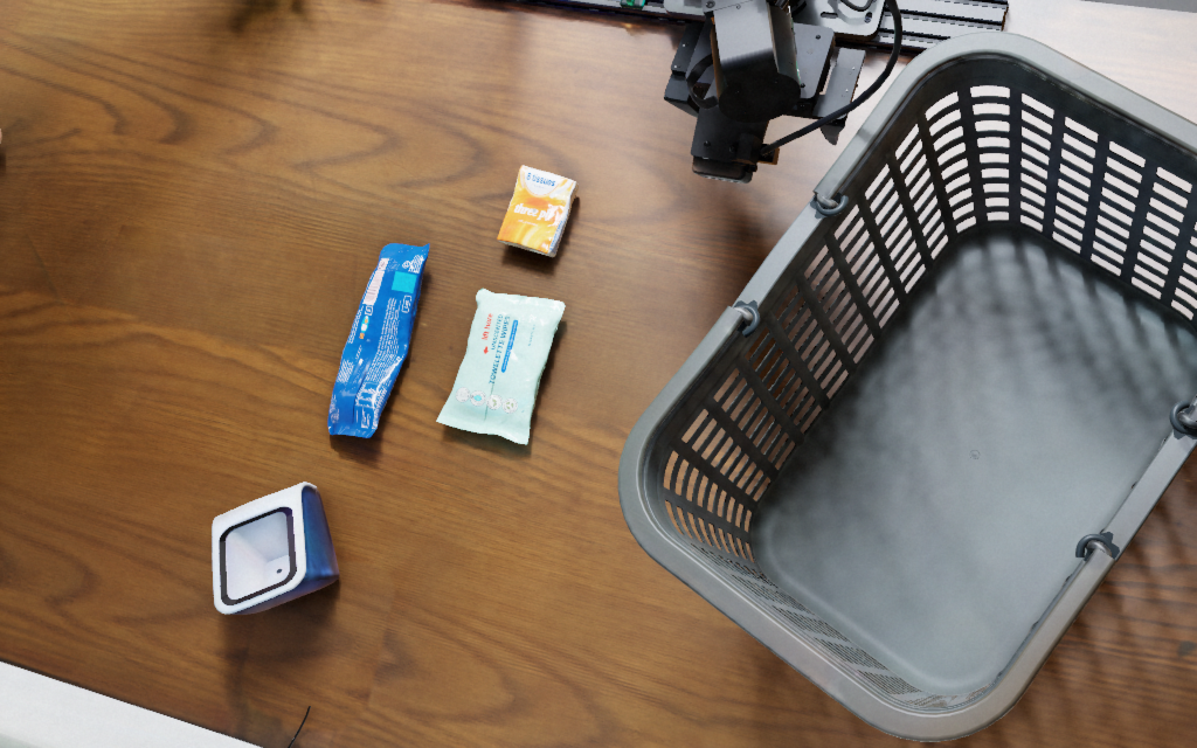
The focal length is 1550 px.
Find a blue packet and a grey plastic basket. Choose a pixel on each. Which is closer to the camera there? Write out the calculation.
Blue packet: at (401, 279), depth ≈ 142.2 cm
Grey plastic basket: at (920, 627), depth ≈ 121.2 cm
Comparison: 121.2 < 142.2
Answer: grey plastic basket
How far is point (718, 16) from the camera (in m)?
1.05
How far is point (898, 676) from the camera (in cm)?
119.0
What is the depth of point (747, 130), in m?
1.15
